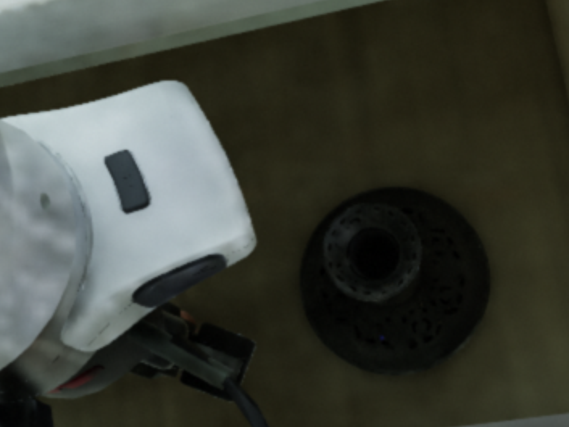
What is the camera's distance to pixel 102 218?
33.5cm

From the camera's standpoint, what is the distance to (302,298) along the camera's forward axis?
0.544m

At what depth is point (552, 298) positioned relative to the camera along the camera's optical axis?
521 millimetres

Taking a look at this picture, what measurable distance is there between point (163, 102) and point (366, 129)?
0.726 feet

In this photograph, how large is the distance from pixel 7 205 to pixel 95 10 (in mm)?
100

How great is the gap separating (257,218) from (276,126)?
5.0 cm

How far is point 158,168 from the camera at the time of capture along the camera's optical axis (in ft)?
1.123

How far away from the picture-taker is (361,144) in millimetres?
556

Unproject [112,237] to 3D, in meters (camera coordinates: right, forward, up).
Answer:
(-0.054, 0.333, -0.008)

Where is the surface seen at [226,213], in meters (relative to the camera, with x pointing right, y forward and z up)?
(-0.018, 0.339, 0.000)

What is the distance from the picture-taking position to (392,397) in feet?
1.731

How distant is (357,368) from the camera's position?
53.4 centimetres

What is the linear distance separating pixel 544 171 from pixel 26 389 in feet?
0.967

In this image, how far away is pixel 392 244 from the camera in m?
0.477

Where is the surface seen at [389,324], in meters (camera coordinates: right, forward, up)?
(0.051, 0.522, -0.054)

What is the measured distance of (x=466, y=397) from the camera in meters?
0.520
